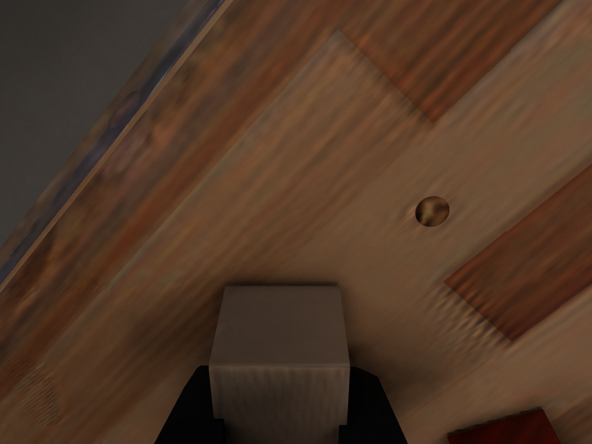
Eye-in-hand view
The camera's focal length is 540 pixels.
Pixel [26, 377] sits 15.0 cm from the camera.
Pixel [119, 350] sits 14.5 cm from the camera.
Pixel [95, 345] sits 14.5 cm from the camera.
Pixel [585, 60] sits 11.0 cm from the camera.
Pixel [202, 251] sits 13.1 cm from the camera.
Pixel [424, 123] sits 11.6 cm from the camera.
